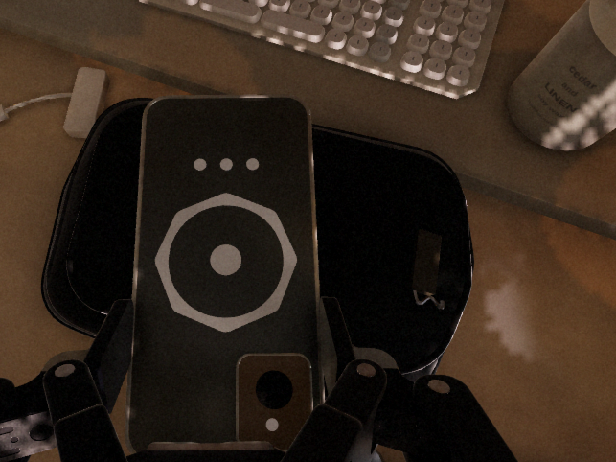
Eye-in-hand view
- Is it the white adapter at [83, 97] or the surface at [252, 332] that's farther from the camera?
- Depth comparison of the white adapter at [83, 97] and the surface at [252, 332]: the farther is the white adapter at [83, 97].
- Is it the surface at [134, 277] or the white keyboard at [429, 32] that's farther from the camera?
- Depth comparison of the surface at [134, 277] and the white keyboard at [429, 32]: the farther is the white keyboard at [429, 32].
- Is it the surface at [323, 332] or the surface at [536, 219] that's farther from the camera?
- Depth comparison of the surface at [323, 332] and the surface at [536, 219]: the farther is the surface at [536, 219].
